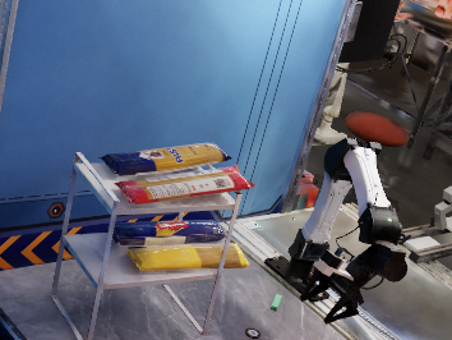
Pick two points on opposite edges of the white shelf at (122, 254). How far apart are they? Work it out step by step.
Actual size ≈ 35.7 cm
Opposite edges: (60, 244), (221, 272)
Size in pixels = √((221 - 60)² + (272 - 244)²) = 163 px
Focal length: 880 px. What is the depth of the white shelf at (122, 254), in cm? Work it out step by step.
Distance from the camera = focal length × actual size / size in pixels = 880 × 35.7 / 163 = 192.7 cm
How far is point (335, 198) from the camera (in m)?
2.160
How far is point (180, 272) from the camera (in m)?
1.892
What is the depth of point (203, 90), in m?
2.208
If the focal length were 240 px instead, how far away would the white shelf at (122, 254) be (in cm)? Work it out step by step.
Distance from the camera = focal length × actual size / size in pixels = 240 × 35.7 / 163 = 52.6 cm
